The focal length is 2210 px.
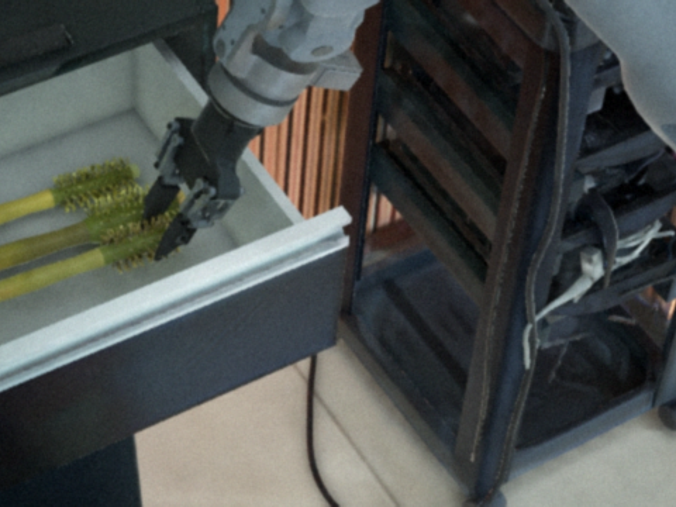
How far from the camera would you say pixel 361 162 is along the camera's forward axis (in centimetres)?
278.3

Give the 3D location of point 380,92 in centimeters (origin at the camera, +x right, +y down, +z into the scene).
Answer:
(5.3, -19.8, 271.6)

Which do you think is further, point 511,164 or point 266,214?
point 511,164

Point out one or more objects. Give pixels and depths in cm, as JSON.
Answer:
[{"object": "small green round brush", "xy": [10, 288], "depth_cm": 192.3}]

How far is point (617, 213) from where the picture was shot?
259.2 centimetres

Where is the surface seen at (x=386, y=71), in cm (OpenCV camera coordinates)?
(6.0, -22.7, 274.5)

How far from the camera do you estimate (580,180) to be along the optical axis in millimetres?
2463

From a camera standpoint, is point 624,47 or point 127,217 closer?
point 624,47

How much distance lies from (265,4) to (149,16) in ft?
0.817

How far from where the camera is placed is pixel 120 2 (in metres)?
1.987

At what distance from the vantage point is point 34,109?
2073mm

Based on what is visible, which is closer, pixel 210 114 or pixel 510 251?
pixel 210 114

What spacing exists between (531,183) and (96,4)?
24.84 inches

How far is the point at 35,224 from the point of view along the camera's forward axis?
2.040 m

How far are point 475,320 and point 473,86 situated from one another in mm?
586

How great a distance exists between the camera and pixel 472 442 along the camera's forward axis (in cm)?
279.5

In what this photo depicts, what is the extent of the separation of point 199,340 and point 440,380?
44.72 inches

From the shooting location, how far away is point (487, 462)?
110.03 inches
